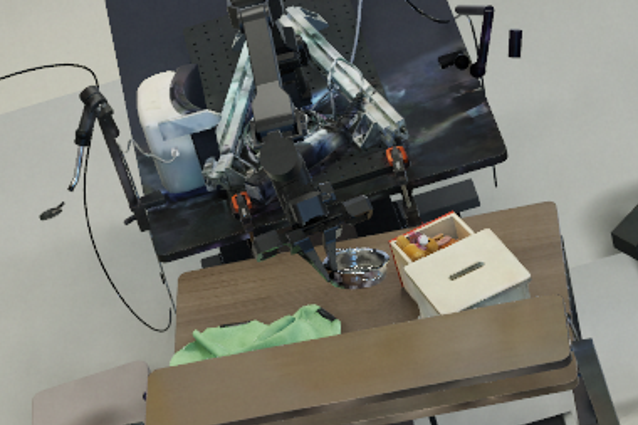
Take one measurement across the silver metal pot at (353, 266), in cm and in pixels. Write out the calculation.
Real size ≈ 9.0 cm
Edge pixels: (325, 268), (385, 268)
Apparent size = 385 − 325 = 60 px
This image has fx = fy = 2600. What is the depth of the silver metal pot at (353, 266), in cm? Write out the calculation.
Depth = focal length × real size / apparent size = 2600 × 9.0 / 60 = 390.0 cm
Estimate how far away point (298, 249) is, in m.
3.907
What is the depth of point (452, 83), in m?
4.431
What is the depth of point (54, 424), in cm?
512.7
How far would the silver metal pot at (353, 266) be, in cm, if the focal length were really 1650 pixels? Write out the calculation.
Depth = focal length × real size / apparent size = 1650 × 9.0 / 60 = 247.5 cm
